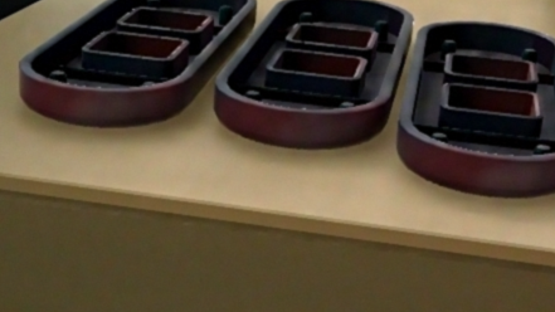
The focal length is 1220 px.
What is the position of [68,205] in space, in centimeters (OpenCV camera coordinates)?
(-4.9, 1.2, 28.6)

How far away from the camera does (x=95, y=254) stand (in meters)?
0.289

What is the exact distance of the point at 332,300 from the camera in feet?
0.926

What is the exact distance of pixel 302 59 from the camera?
369 millimetres

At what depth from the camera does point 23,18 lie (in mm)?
421

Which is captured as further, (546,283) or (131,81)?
(131,81)

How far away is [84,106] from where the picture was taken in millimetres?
314

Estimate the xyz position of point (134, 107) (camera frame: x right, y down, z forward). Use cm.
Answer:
(-3.7, -1.3, 31.6)

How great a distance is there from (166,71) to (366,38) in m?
0.079

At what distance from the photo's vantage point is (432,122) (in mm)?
337

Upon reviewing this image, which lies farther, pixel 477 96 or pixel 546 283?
pixel 477 96

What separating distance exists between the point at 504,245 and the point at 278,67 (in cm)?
11.7

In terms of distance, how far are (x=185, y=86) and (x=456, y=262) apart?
3.74 inches

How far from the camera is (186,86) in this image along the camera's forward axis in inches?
12.95

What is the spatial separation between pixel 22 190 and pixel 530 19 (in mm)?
255

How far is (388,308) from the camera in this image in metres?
0.281

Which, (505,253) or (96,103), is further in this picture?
(96,103)
